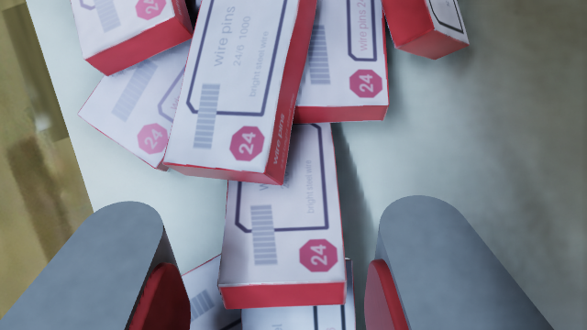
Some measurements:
1. Are the camera and point (97,22) less than 79 mm apart? Write 1 for yes and 0 for no.
0
2. What's the depth of point (168,160) in this frame?
About 157 mm.
3. How far away from the viewer does point (459,266) sit?
About 103 mm.
4. Camera-to-point (521,232) range?
About 190 mm.
5. Which is nearer in depth, point (394,287) or point (193,26)?
Point (394,287).
6. What distance separates point (461,127) from the camera?
About 194 mm.
